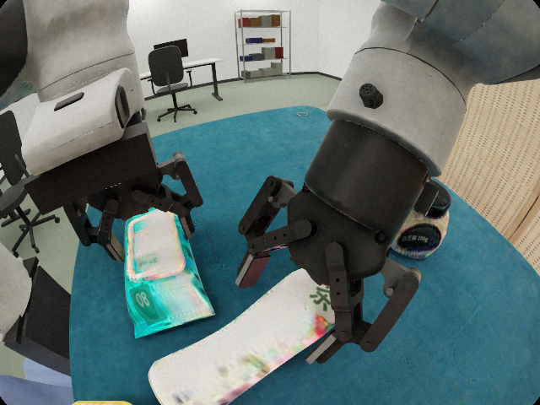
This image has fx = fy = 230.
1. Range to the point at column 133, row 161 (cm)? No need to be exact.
Close to 12 cm.
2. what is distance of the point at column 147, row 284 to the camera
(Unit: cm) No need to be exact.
About 21 cm.
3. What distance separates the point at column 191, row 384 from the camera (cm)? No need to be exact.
I'd say 12 cm.
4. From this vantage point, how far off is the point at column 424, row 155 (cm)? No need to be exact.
The point at column 424, row 155 sits about 10 cm away.
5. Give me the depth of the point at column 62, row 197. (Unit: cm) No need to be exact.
Close to 10 cm.
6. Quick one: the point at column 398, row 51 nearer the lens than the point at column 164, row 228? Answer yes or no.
yes
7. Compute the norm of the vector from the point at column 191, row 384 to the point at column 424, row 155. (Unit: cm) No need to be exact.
About 21 cm.
